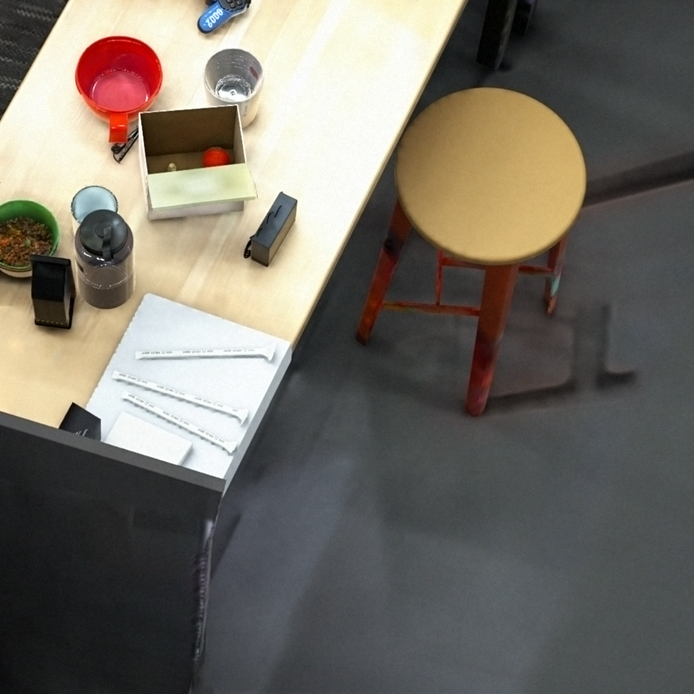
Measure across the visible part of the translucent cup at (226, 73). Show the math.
Real size ≈ 9.4 cm
Opposite edges: (204, 73), (263, 73)
Size in pixels = 263 - 204 = 59 px
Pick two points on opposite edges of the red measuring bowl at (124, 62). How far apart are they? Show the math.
Real size ≈ 13.7 cm
Opposite edges: (88, 105), (160, 62)
Size in pixels = sqrt((160 - 88)^2 + (105 - 62)^2) = 84 px
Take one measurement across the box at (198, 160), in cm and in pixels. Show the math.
Real size ≈ 16.6 cm
Opposite edges: (140, 166), (245, 156)
Size in pixels = sqrt((245 - 140)^2 + (166 - 156)^2) = 105 px
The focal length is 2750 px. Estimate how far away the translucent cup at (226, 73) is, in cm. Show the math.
Depth = focal length * real size / size in pixels = 2750 * 9.4 / 59 = 438.1 cm
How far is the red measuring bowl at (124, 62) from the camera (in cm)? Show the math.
Depth = focal length * real size / size in pixels = 2750 * 13.7 / 84 = 448.5 cm
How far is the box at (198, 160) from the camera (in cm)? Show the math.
Depth = focal length * real size / size in pixels = 2750 * 16.6 / 105 = 434.8 cm
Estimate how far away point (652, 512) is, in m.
5.285
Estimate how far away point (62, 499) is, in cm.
345.3
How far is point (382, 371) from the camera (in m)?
5.363
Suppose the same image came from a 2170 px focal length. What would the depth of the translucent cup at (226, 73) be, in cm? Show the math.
Depth = focal length * real size / size in pixels = 2170 * 9.4 / 59 = 345.7 cm
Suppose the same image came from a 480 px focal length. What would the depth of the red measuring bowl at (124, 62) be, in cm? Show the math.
Depth = focal length * real size / size in pixels = 480 * 13.7 / 84 = 78.3 cm
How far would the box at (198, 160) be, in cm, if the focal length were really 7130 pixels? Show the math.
Depth = focal length * real size / size in pixels = 7130 * 16.6 / 105 = 1127.2 cm
